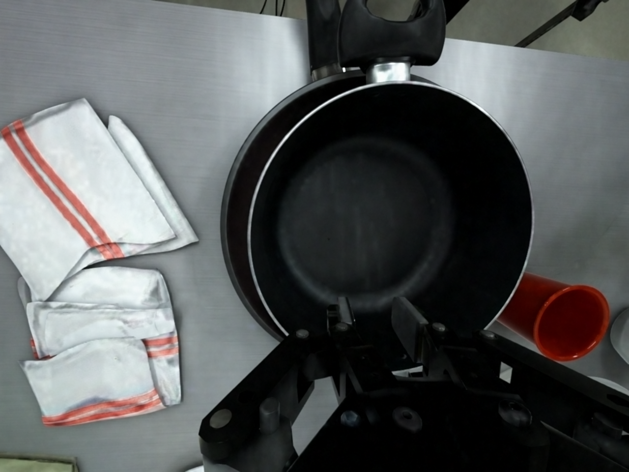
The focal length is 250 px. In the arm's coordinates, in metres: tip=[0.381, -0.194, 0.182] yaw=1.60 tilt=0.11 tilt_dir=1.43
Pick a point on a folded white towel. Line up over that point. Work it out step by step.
Folded white towel: at (124, 330)
Where the gripper would land: (331, 255)
Gap right in the picture ≈ -0.236 m
Gap up in the picture ≈ -0.074 m
Picture right, in the arm's axes = (cos(yaw), sin(yaw)) = (cos(1.60), sin(1.60)) = (-0.029, 1.000)
Picture up, in the arm's axes = (-sin(yaw), cos(yaw)) = (-1.000, -0.029)
Move = gap right × picture right + gap up × picture up = -0.236 × (-0.029, 1.000) + (-0.074) × (-1.000, -0.029) = (0.081, -0.234) m
Target = tip + move = (0.381, -0.194) + (0.081, -0.234) = (0.462, -0.428) m
Distance to move = √(0.081² + (-0.234)²) = 0.248 m
Already lined up (within 0.02 m)? 0.248 ≥ 0.02, so no
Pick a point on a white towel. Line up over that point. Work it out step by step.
White towel: at (77, 180)
Where the gripper would land: (331, 255)
Gap right in the picture ≈ -0.271 m
Gap up in the picture ≈ 0.090 m
Picture right, in the arm's axes = (cos(yaw), sin(yaw)) = (cos(1.60), sin(1.60)) = (-0.029, 1.000)
Picture up, in the arm's axes = (-sin(yaw), cos(yaw)) = (-1.000, -0.029)
Move = gap right × picture right + gap up × picture up = -0.271 × (-0.029, 1.000) + 0.090 × (-1.000, -0.029) = (-0.082, -0.274) m
Target = tip + move = (0.381, -0.194) + (-0.082, -0.274) = (0.299, -0.468) m
Distance to move = √((-0.082)² + (-0.274)²) = 0.286 m
Already lined up (within 0.02 m)? 0.286 ≥ 0.02, so no
